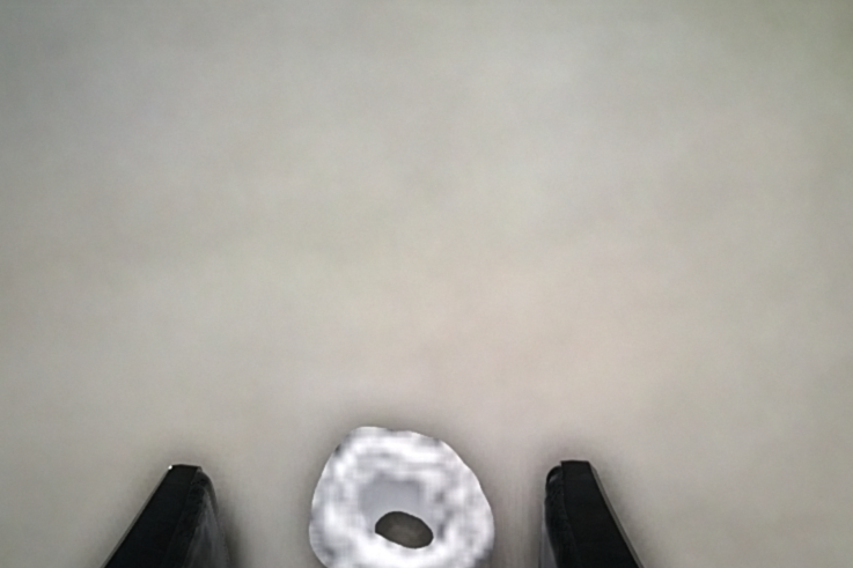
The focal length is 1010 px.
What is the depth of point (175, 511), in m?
0.111
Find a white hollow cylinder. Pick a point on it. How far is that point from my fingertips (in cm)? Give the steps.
Where the fingertips would meet: pixel (383, 516), depth ~ 12.6 cm
White hollow cylinder: pixel (432, 473), depth ~ 10.8 cm
Ahead = object depth - fingertip depth = 10.8 - 12.6 = -1.8 cm
Right of the fingertips ~ 0.6 cm
Down from the fingertips ~ -0.7 cm
Distance = sqrt(ahead**2 + right**2 + down**2) = sqrt((-1.8)**2 + 0.6**2 + (-0.7)**2) = 2.0 cm
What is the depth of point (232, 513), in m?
0.131
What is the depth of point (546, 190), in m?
0.144
